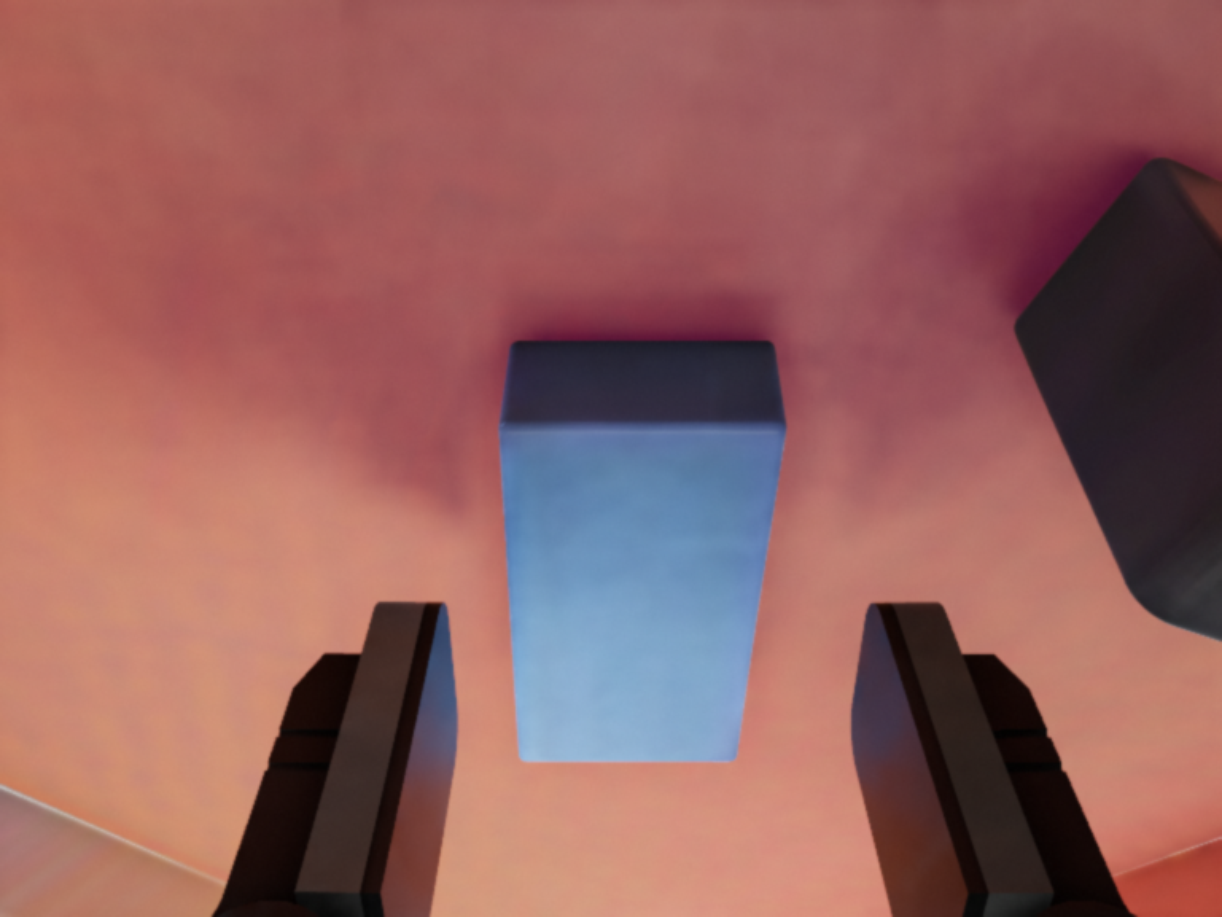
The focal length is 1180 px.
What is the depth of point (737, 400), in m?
0.121
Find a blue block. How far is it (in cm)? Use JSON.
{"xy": [654, 565], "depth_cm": 13.3}
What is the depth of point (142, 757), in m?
0.187
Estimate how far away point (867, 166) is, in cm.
11.7
